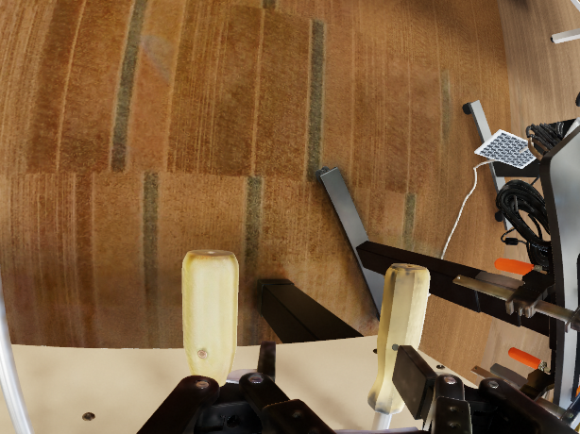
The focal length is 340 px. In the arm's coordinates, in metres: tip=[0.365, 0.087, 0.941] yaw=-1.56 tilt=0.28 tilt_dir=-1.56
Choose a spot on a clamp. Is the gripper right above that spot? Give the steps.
Clamp: pixel (535, 291)
Spot straight below the gripper: (206, 226)
Gap right in the image ≈ 0.372 m
Gap up in the image ≈ -0.005 m
Image right, in the arm's axes = (cos(yaw), sin(yaw)) = (cos(-1.56), sin(-1.56)) = (0.011, -1.000)
Image up, in the arm's axes = (-sin(yaw), cos(yaw)) = (1.000, 0.011)
Move = gap right × image right + gap up × image up = 0.372 × (0.011, -1.000) + (-0.005) × (1.000, 0.011) = (-0.001, -0.372) m
Goal = tip + move = (0.365, 0.087) + (-0.001, -0.372) = (0.364, -0.285) m
Distance to move = √((-0.001)² + (-0.372)²) = 0.372 m
Lined up (within 0.02 m)? 0.372 ≥ 0.02, so no
